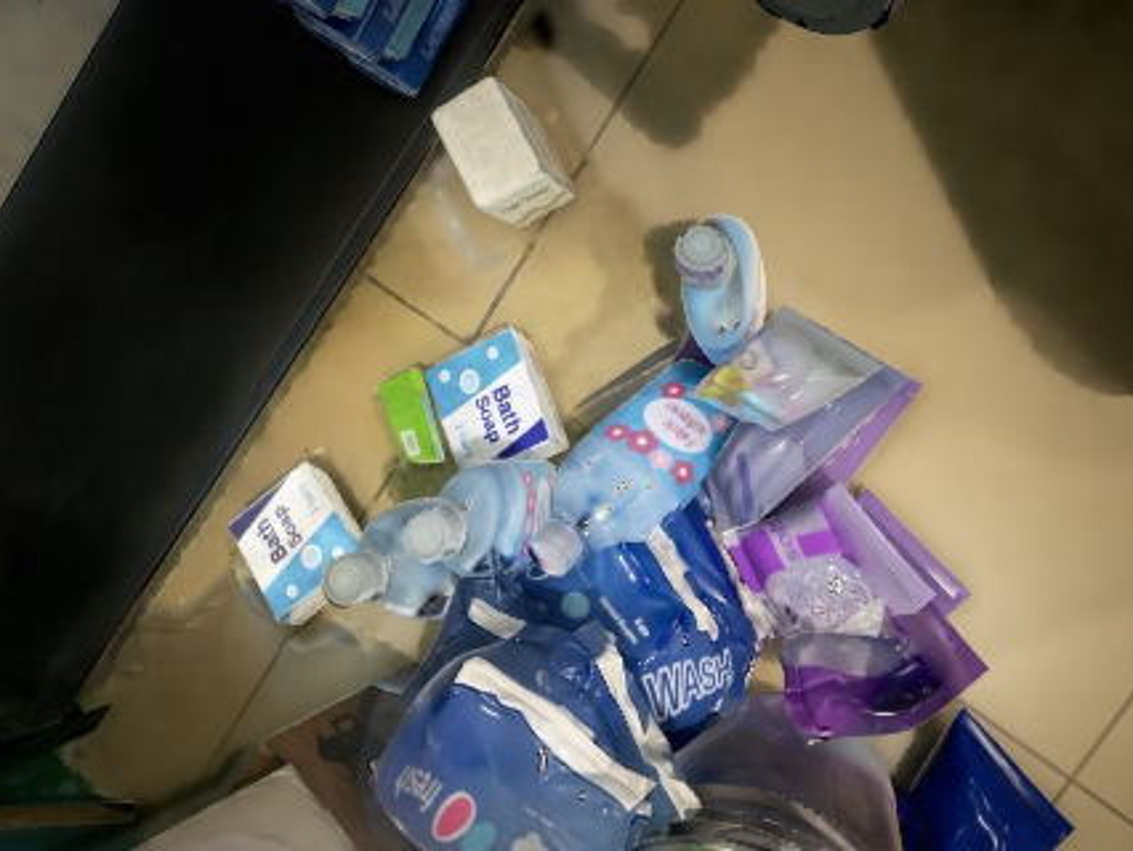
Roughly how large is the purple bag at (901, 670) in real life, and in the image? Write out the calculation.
Actual size ≈ 12.3 cm
Endpoints: (784, 699), (975, 652)
Size in pixels = √((975 - 784)² + (699 - 652)²) = 197 px
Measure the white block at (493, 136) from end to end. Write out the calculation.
Actual size ≈ 11.0 cm
Endpoints: (468, 88), (537, 219)
Size in pixels = √((537 - 468)² + (219 - 88)²) = 148 px
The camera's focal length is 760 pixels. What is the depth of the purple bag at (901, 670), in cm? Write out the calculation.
Depth = focal length × actual size / size in pixels = 760 × 12.3 / 197 = 47.5 cm
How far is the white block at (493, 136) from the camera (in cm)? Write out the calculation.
Depth = focal length × actual size / size in pixels = 760 × 11.0 / 148 = 56.5 cm
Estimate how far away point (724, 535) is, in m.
0.51
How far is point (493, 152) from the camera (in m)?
0.54
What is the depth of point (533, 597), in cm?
49.1
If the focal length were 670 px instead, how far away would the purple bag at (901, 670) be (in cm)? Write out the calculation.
Depth = focal length × actual size / size in pixels = 670 × 12.3 / 197 = 41.8 cm
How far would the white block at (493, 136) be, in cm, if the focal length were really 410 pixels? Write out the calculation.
Depth = focal length × actual size / size in pixels = 410 × 11.0 / 148 = 30.5 cm
